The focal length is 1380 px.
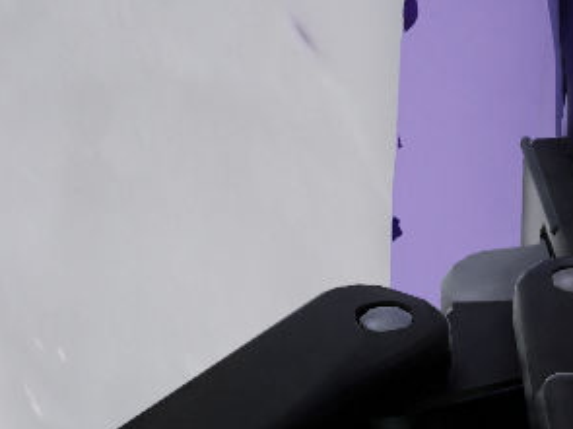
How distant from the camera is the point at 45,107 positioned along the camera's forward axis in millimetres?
441

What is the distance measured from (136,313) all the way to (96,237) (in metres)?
0.03

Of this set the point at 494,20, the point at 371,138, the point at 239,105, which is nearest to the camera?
the point at 494,20

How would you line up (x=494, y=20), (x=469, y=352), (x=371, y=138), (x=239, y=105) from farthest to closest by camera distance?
(x=239, y=105)
(x=371, y=138)
(x=494, y=20)
(x=469, y=352)

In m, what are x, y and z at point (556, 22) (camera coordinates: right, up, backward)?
(0.034, 0.024, -0.170)

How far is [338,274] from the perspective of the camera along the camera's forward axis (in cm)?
31.6

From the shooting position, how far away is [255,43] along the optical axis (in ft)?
1.03

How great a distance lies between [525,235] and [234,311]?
0.21m

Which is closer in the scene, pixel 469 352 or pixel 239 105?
pixel 469 352

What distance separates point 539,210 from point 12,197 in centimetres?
36.4

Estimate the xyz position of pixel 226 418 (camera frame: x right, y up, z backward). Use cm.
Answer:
(-0.5, -1.6, -10.8)

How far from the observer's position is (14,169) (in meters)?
0.49

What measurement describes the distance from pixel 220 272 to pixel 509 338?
0.24 metres

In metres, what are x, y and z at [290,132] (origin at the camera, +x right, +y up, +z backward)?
(0.001, 0.019, -0.314)

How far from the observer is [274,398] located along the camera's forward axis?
4.36 inches

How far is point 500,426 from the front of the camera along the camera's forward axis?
12.2 centimetres

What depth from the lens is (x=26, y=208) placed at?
0.49 m

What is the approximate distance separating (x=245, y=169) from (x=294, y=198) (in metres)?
0.02

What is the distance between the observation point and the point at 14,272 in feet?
1.72

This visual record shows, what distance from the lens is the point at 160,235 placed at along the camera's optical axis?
396 millimetres

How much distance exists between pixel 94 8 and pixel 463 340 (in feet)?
0.90

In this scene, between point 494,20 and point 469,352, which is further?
point 494,20
